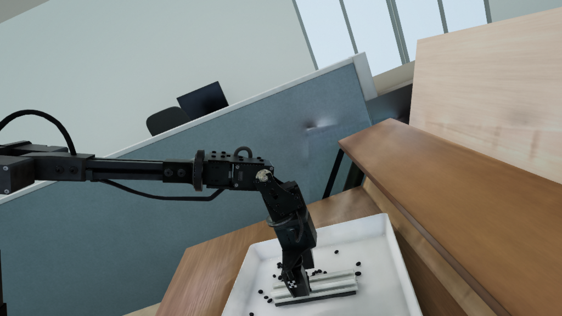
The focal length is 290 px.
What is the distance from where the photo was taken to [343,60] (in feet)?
2.399

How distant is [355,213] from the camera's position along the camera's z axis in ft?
1.865

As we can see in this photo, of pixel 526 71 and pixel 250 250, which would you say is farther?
pixel 250 250

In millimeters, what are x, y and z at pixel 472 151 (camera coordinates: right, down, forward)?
(252, -9, 379)

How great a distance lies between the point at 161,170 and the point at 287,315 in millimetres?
259

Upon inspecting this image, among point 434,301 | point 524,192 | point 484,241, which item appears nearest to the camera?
point 484,241

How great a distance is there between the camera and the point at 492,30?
0.392 metres

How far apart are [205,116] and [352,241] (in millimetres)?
493

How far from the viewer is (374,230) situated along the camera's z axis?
0.480m

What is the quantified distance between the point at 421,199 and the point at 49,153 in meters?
0.418

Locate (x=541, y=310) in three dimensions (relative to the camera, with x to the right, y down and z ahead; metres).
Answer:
(0.166, 0.097, 0.183)

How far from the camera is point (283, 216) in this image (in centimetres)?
36.0

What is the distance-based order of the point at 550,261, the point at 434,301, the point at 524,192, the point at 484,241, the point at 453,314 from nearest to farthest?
the point at 550,261
the point at 484,241
the point at 524,192
the point at 453,314
the point at 434,301

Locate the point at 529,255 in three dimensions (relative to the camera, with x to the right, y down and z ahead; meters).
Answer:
(0.189, 0.074, 0.219)

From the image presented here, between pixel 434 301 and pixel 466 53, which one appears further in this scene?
pixel 466 53

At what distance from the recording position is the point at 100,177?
31.4 centimetres

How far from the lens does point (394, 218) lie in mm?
496

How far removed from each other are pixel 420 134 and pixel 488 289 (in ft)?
1.071

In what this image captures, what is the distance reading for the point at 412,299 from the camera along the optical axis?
320 mm

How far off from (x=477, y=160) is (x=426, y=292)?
0.174 meters

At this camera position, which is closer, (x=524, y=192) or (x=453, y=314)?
(x=524, y=192)

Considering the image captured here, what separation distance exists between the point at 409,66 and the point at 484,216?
0.882 meters

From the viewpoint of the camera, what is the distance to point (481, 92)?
41.6cm
